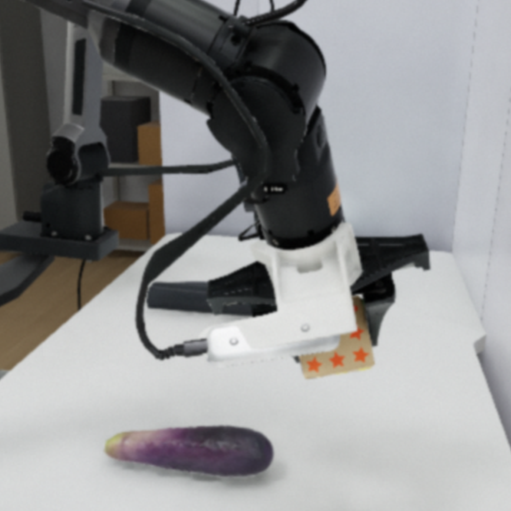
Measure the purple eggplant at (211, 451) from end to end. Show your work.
Actual span ~ 16.0 cm
Opposite edges: (102, 451), (274, 451)
Span in the image = 274 - 102 = 172 px
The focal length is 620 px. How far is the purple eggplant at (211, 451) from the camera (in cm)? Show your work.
Depth = focal length * actual span / span in the image = 620 * 16.0 / 172 = 57.7 cm
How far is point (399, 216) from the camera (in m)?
1.262
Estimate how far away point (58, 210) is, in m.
1.021
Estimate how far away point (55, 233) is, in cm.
102.6
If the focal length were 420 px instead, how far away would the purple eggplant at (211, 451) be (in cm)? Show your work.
Depth = focal length * actual span / span in the image = 420 * 16.0 / 172 = 39.1 cm
